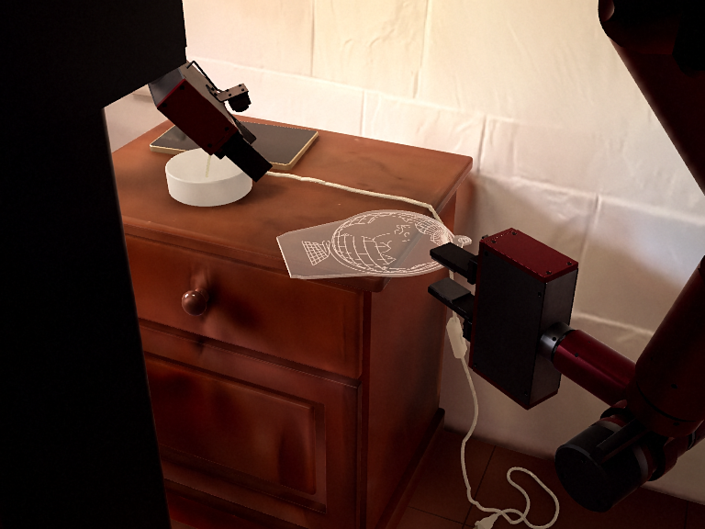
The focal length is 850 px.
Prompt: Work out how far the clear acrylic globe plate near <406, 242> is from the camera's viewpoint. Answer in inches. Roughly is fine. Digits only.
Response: 36

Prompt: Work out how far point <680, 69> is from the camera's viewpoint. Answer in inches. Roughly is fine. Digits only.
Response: 12

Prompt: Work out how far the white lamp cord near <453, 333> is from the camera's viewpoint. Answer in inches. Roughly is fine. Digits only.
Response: 42

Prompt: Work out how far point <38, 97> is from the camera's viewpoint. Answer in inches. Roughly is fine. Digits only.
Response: 17

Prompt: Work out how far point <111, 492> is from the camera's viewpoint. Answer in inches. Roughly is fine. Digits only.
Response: 27

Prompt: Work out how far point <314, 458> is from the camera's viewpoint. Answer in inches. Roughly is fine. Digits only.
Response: 42

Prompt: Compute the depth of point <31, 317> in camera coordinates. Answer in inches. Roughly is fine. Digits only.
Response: 21

